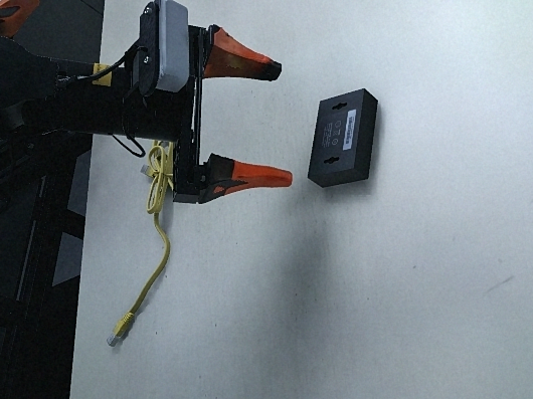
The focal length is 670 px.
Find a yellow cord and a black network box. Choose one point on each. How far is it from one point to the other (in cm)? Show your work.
Yellow cord: at (117, 333), depth ≈ 71.6 cm
Black network box: at (345, 152), depth ≈ 59.2 cm
Offset in the image plane ≈ 30.3 cm
Depth offset = 71.6 - 59.2 = 12.4 cm
Straight-line distance = √(offset in the image plane² + depth offset²) = √(30.3² + 12.4²) = 32.7 cm
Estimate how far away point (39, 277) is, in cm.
96.3
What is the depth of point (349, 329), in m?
0.541
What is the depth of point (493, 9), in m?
0.583
